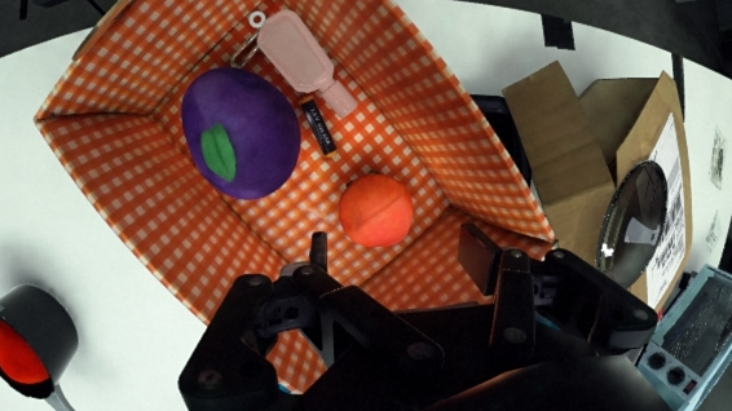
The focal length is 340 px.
Identify whether the glass lid @ x=645, y=202 is left or right of the gripper in the image. Answer: right
To center the black pot @ x=61, y=348 on the gripper's axis, what sideways and vertical motion is required (inches)? Leave out the unit. Use signs: + is left and down. Answer: (+12.0, +6.2)
Looking at the image, how far left or right of the fingertips is the purple eggplant toy @ x=245, y=151 (inches)? Leave out the unit. Use signs: + is left. Answer: +3.0
Looking through the gripper camera, what's the vertical distance between the gripper's aim line and the purple eggplant toy @ x=245, y=151 (inches)? Leave out the unit. Positive means down. Answer: -1.7
Which direction along each gripper axis, and how far, to get the fingertips on the spot at pixel x=150, y=331 (inches)? Leave out the unit. Use signs: + is left and down and forward. Answer: (+8.5, +6.2, +3.7)
can u tell if the spot at pixel x=448, y=116 is left or right of gripper Answer: right
